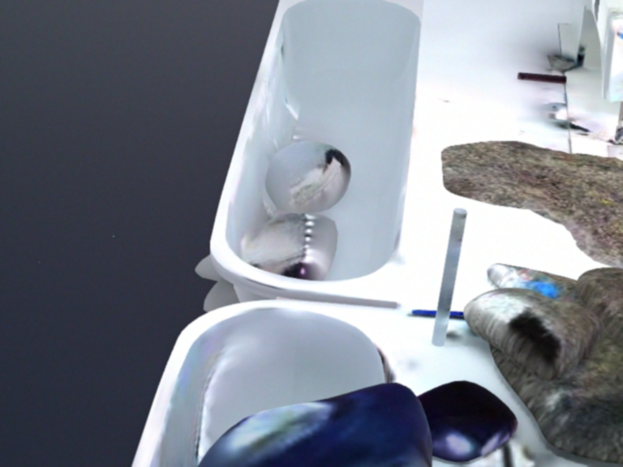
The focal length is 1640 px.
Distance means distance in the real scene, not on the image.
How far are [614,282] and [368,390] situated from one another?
47.1cm

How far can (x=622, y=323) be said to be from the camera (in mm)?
2154

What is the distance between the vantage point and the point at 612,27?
8.594ft

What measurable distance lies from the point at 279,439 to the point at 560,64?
4.565ft

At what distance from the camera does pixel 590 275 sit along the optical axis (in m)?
2.266

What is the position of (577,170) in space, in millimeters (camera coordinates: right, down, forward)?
(426, -101, 2635)

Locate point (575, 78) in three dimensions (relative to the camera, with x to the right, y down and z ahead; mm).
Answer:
(476, -280, 2963)

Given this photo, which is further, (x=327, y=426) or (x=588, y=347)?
(x=588, y=347)

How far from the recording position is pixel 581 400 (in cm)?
202.5

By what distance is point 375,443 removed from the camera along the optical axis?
1842 millimetres

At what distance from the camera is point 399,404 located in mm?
1927

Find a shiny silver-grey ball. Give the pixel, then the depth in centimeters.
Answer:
[289,186], 274.5 centimeters

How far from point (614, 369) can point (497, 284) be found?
27.4cm

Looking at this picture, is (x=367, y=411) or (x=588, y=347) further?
(x=588, y=347)

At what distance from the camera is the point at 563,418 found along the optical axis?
1.998 m

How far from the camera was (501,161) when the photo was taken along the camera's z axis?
2.653 m

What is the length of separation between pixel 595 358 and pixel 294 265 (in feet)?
1.971

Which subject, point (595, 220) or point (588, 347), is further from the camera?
point (595, 220)
